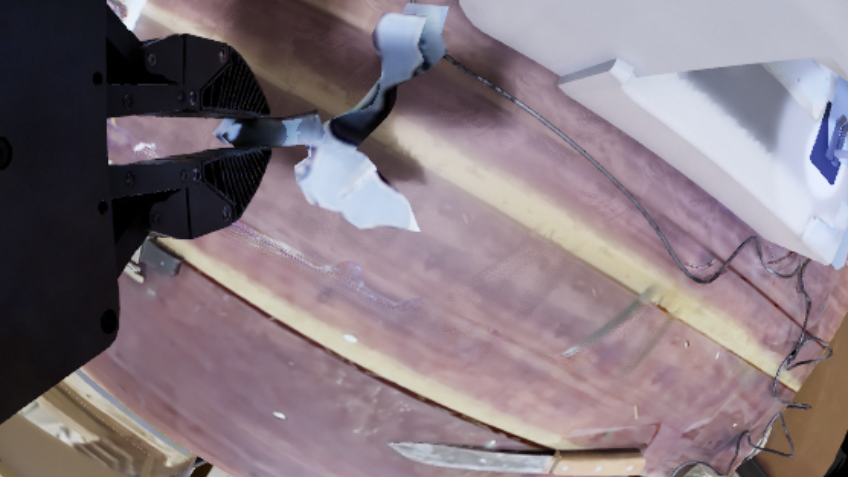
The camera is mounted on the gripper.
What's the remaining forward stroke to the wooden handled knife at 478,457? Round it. That'd be 10 cm.
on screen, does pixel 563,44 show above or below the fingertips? Pixel 563,44 appears above the fingertips in the 2D image.
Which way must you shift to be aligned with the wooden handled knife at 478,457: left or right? Right for the wooden handled knife at 478,457.
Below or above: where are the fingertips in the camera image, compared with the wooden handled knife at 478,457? In the camera image, the fingertips are above the wooden handled knife at 478,457.
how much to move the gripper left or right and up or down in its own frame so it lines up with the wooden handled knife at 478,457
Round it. It's 13 cm to the right and 28 cm down in the gripper's frame.
